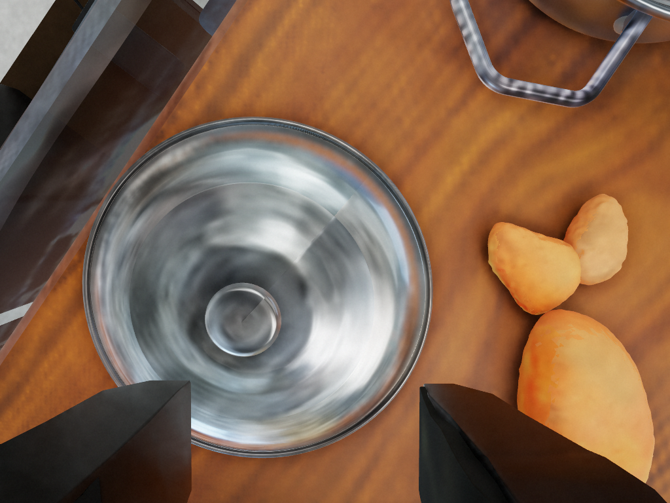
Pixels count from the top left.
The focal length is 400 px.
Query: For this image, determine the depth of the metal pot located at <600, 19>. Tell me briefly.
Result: It's about 9.0 centimetres away.
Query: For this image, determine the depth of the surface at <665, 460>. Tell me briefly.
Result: It's about 12.1 centimetres away.
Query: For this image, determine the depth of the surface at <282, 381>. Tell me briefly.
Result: It's about 10.1 centimetres away.
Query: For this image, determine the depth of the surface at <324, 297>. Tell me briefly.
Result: It's about 9.8 centimetres away.
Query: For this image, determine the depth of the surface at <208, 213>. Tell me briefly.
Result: It's about 9.6 centimetres away.
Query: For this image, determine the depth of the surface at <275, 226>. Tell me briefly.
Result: It's about 9.6 centimetres away.
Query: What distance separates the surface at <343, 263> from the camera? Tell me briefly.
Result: About 9.8 centimetres.
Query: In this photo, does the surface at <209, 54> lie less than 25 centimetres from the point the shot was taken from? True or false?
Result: True
